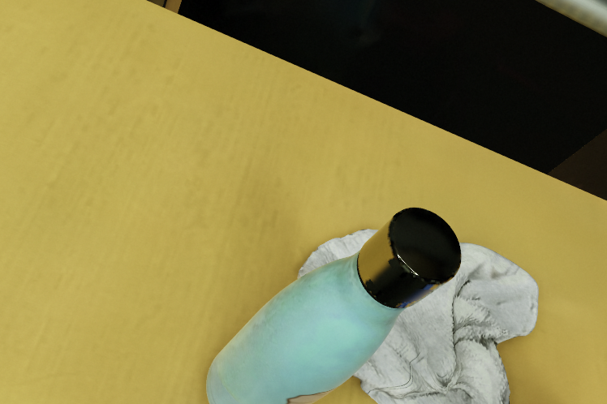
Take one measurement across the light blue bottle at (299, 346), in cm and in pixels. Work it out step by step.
Real size ≈ 6.3 cm
Endpoints: (266, 304), (333, 390)
Size in pixels = √((333 − 266)² + (390 − 304)²) = 109 px
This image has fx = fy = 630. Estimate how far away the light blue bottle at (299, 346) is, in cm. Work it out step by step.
Depth = focal length × real size ÷ size in pixels = 630 × 6.3 ÷ 109 = 36.4 cm
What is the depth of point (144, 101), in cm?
58.0
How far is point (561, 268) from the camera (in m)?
0.694
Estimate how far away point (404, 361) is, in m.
0.529
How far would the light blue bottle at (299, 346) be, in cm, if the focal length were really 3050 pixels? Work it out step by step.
Depth = focal length × real size ÷ size in pixels = 3050 × 6.3 ÷ 109 = 176.3 cm
